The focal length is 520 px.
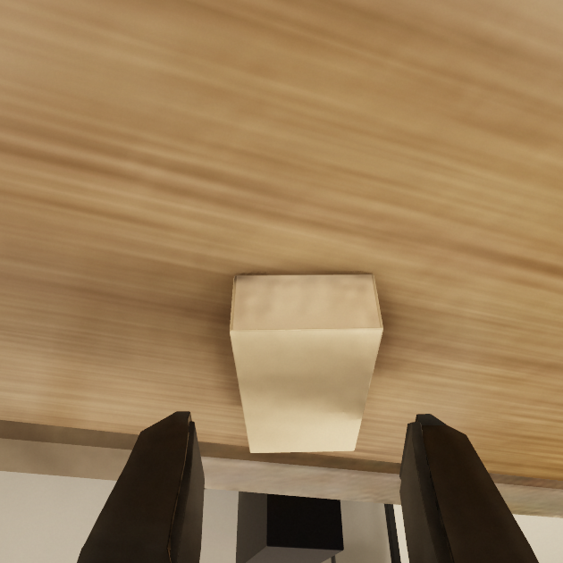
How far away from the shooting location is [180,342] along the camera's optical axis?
12.9cm

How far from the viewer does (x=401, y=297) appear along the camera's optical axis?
4.58 inches

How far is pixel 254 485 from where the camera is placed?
0.207m

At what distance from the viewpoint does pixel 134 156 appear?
0.088m

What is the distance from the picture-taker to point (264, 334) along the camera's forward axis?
0.102 m

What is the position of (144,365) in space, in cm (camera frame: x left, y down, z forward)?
(3.6, 2.2, 13.7)

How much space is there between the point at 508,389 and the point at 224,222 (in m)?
0.101

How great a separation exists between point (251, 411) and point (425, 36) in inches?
3.50

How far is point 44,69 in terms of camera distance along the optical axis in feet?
0.250

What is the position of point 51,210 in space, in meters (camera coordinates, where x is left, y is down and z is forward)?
(0.042, -0.013, 0.096)

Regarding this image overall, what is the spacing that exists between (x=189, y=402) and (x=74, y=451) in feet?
0.181

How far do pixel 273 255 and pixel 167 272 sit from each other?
0.074ft

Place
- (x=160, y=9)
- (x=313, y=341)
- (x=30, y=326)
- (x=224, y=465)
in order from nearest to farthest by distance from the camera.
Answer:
(x=160, y=9)
(x=313, y=341)
(x=30, y=326)
(x=224, y=465)

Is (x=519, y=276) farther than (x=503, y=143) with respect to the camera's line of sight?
Yes

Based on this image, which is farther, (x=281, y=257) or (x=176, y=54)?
(x=281, y=257)

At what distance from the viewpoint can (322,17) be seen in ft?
0.233

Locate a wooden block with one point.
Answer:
(287, 392)

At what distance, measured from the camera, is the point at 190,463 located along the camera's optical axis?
0.336 ft
